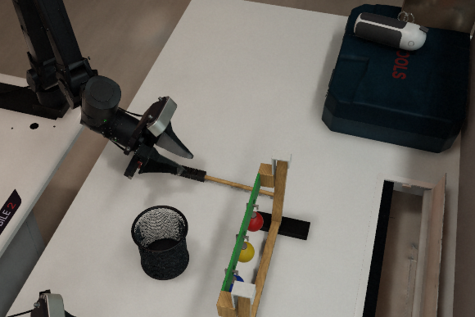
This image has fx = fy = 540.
the black basket at (164, 270) - width (cm):
8.3
the green crossbar at (264, 170) z-depth (cm):
87.1
the black basket at (164, 270) observed depth (cm):
90.1
